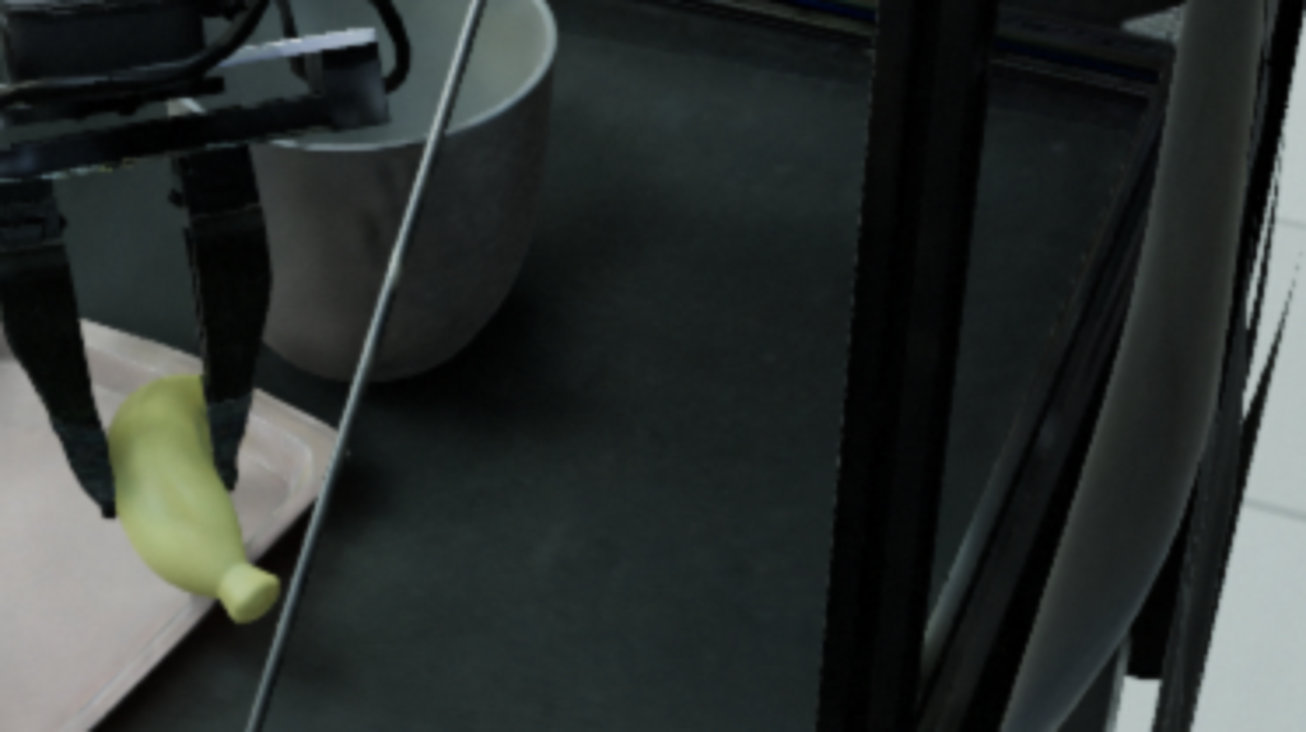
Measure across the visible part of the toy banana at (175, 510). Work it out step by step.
Physical span ≈ 3.0 cm
Opposite edges: (123, 531), (227, 491)
Span in the image = √((227 − 123)² + (531 − 491)²) = 111 px
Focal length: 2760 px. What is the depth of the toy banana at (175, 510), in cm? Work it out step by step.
Depth = focal length × physical span / span in the image = 2760 × 3.0 / 111 = 74.6 cm
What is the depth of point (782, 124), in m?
1.017
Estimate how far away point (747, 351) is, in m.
0.915
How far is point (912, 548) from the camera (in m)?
0.612
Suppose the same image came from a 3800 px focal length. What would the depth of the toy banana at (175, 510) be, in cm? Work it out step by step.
Depth = focal length × physical span / span in the image = 3800 × 3.0 / 111 = 102.7 cm
